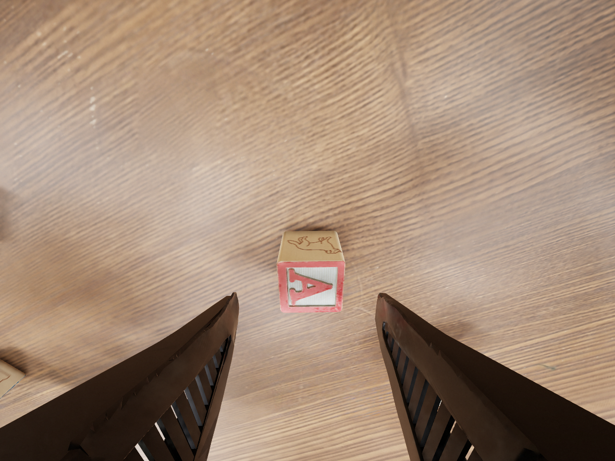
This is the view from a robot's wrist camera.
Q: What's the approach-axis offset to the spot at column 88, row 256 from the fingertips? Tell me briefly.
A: The spot at column 88, row 256 is 3.9 centimetres ahead.
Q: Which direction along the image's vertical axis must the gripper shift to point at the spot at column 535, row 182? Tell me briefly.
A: Go up.
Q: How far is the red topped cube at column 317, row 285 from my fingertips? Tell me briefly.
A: Distance is 1.1 centimetres.
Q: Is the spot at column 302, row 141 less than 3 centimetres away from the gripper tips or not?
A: no
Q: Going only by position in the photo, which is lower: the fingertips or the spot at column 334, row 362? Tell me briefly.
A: The spot at column 334, row 362 is lower in the photo.
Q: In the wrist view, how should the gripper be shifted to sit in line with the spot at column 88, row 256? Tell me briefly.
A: Move the gripper 12.5 centimetres left and 0.0 centimetres up.
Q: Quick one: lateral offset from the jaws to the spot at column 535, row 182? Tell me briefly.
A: I'd say 11.4 centimetres right.
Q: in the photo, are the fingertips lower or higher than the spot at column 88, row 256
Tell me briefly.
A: In the photo, the fingertips appear lower than the spot at column 88, row 256.
